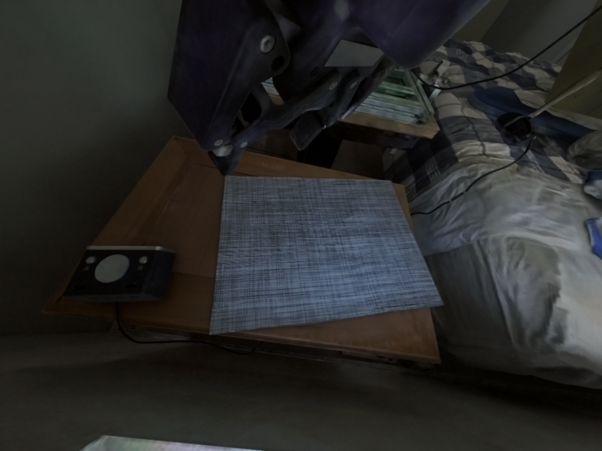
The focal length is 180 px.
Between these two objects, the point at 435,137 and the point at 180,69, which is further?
the point at 435,137

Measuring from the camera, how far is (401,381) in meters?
0.57

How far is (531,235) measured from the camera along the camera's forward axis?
47.3 centimetres

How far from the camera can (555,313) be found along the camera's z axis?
37.9 centimetres

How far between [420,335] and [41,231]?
0.89 metres

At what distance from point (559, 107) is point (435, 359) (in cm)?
119.8

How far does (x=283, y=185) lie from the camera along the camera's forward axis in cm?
45.6

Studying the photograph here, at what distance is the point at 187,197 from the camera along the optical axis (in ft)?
1.31

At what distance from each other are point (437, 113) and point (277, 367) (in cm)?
109.3

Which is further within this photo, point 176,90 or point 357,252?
point 357,252

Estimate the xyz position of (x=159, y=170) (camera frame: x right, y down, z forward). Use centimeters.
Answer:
(-32.3, -12.5, 41.9)

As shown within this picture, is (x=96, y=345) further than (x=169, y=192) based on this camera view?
Yes

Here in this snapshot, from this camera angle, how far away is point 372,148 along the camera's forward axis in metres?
1.65

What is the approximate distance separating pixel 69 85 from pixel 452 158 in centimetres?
111.5

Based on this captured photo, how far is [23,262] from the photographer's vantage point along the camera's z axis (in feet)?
1.41

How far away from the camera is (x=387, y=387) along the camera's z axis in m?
0.48

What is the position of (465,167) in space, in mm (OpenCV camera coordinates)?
(544, -192, 610)
